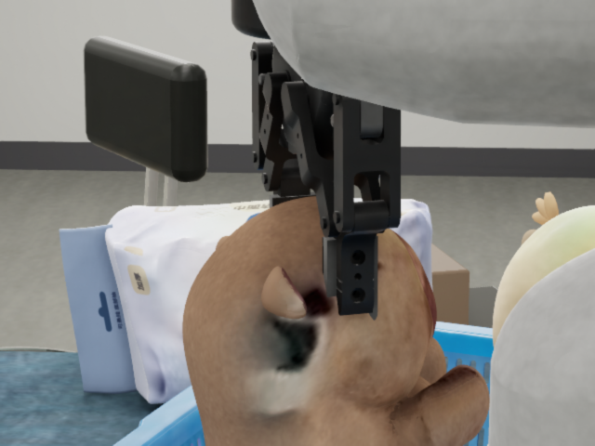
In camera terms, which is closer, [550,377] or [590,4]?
[590,4]

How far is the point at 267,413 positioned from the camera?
0.753 metres

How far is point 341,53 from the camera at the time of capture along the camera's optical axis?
0.492 meters

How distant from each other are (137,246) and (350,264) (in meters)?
0.390

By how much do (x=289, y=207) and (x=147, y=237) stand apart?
34.9 cm

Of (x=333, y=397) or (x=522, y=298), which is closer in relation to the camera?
(x=522, y=298)

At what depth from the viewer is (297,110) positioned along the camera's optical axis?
758 mm

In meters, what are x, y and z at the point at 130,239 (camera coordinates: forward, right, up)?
(1.132, -0.103, -0.010)

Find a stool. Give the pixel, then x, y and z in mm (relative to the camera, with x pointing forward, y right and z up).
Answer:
(150, 131), at (2020, -162, 101)

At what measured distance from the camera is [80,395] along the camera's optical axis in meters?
1.178

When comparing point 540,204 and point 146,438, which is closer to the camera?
point 146,438

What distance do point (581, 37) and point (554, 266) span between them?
366 millimetres

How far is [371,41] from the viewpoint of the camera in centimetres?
48.4

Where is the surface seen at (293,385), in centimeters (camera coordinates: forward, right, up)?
(75.6, -0.2, -6.7)

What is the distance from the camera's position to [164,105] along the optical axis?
198.1 cm

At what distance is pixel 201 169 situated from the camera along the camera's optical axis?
1.984 m

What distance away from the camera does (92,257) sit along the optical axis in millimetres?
1163

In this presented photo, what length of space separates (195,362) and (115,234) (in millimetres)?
374
